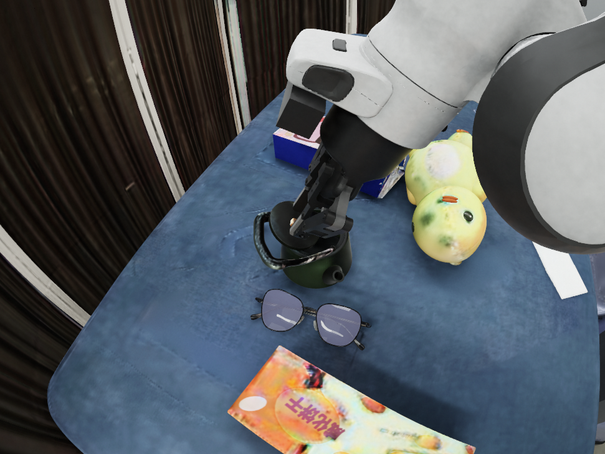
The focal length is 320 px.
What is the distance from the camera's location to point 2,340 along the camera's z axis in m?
0.305

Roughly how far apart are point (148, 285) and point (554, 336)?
566 millimetres

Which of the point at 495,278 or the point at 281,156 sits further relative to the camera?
the point at 281,156

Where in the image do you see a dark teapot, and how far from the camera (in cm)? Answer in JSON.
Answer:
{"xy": [309, 268], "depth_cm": 37.0}

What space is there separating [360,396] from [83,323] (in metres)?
0.762

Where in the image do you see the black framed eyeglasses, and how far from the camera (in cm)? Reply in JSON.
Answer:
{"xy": [270, 310], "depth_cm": 36.6}

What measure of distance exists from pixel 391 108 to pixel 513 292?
33.7cm

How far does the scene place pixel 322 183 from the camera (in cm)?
28.5

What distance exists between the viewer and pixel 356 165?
243 millimetres

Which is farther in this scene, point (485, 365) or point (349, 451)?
point (485, 365)

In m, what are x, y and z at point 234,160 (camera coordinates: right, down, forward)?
(-0.125, -0.122, 0.570)

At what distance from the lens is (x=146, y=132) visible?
740mm

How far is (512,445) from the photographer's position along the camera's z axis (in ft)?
0.800

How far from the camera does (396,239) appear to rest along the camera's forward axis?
439 millimetres

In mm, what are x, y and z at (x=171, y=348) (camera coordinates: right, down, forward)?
(-160, 148, 348)

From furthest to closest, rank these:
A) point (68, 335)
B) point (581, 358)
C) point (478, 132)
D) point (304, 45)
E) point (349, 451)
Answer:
point (68, 335) → point (581, 358) → point (349, 451) → point (304, 45) → point (478, 132)

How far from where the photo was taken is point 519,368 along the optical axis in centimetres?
30.2

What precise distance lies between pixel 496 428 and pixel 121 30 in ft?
3.151

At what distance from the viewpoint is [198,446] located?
0.897 ft
